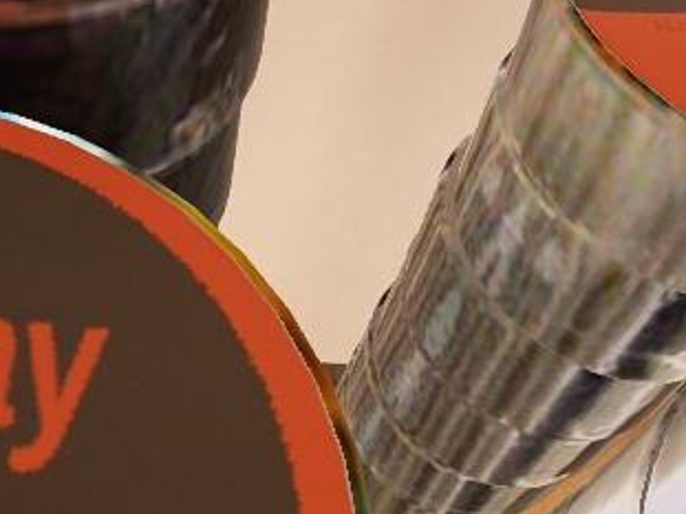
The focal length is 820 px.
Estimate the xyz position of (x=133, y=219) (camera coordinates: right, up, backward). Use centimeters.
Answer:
(-2.6, 0.4, -10.0)

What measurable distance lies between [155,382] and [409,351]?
0.244m

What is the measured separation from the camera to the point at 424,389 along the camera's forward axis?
0.322 m

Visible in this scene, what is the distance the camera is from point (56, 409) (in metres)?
0.082

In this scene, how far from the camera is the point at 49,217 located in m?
0.097

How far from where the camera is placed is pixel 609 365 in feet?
0.827

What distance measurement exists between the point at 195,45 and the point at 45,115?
32mm

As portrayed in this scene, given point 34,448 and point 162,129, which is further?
point 162,129

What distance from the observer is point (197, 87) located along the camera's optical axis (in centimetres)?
16.4

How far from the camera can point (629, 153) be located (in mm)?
198

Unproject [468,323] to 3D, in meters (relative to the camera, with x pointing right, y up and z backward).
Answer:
(0.043, -0.023, -0.279)

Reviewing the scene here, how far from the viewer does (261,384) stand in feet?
0.294

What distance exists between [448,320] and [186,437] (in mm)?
213

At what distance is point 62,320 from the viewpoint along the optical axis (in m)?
0.089

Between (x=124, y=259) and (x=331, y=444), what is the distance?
3.3 centimetres
